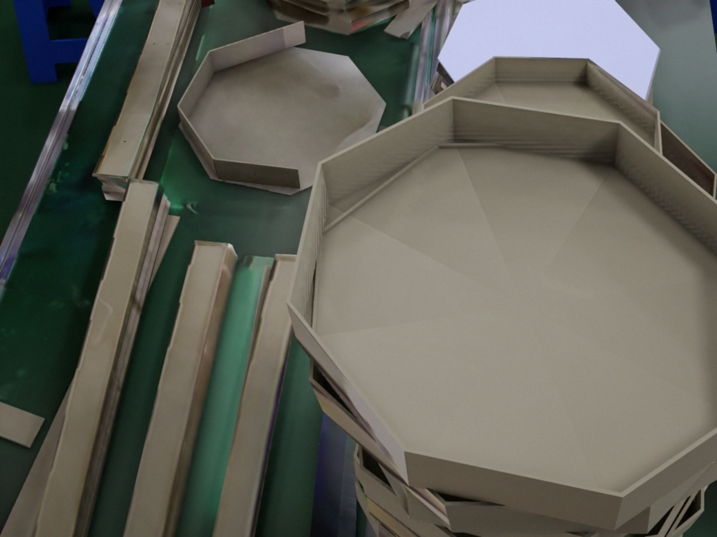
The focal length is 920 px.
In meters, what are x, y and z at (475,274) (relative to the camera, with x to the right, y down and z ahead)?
(0.097, 0.005, 0.770)

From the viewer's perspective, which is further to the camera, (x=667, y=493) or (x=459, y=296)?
(x=459, y=296)

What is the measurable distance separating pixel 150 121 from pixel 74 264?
0.283 metres

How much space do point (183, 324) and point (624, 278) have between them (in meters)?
0.789

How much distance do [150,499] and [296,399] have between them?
0.251 m

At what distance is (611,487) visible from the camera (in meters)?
0.664

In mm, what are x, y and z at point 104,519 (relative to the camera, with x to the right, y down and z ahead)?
(-346, 342, 1257)

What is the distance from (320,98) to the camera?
1.687 meters

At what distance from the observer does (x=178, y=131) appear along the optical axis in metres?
1.656

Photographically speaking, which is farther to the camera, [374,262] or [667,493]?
[374,262]

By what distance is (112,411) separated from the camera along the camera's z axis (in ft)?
4.327

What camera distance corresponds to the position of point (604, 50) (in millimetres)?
1561

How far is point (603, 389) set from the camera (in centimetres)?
70.7

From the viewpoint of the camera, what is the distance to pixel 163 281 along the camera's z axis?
4.838ft

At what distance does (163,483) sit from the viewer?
124.2 centimetres

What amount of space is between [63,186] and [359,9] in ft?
2.122

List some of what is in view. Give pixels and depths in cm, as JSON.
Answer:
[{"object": "stacked cardboard tray", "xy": [537, 359], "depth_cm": 72.4}]

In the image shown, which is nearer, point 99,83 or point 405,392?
point 405,392
